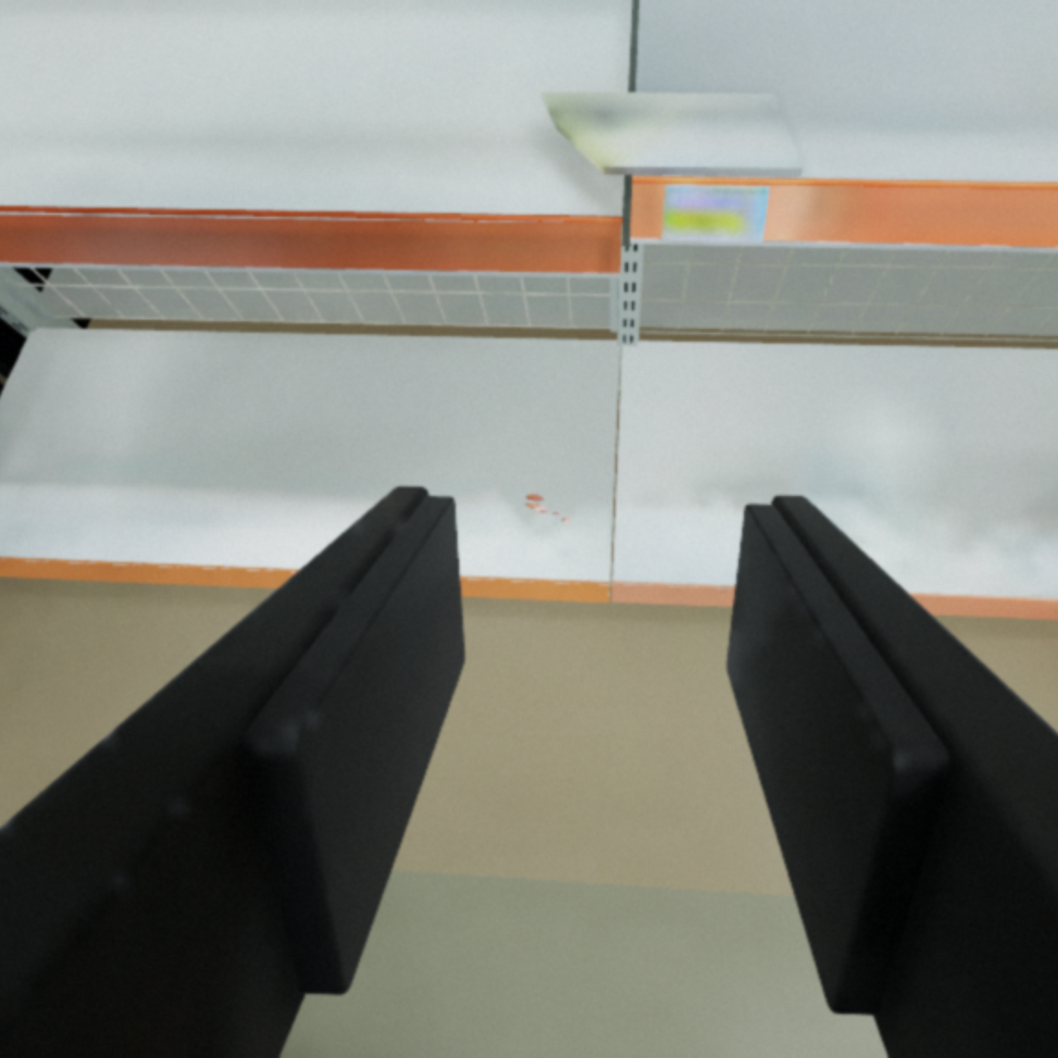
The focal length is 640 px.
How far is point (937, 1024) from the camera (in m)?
0.035
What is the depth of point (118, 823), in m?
0.029
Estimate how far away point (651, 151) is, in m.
0.341
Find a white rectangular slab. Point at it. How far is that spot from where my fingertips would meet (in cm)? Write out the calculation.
Where the fingertips would meet: at (597, 586), depth ~ 7.7 cm
White rectangular slab: at (658, 147), depth ~ 34.1 cm
Ahead = object depth - fingertip depth = 34.1 - 7.7 = 26.4 cm
Right of the fingertips ~ 3.7 cm
Down from the fingertips ~ -21.0 cm
Distance = sqrt(ahead**2 + right**2 + down**2) = sqrt(26.4**2 + 3.7**2 + (-21.0)**2) = 33.9 cm
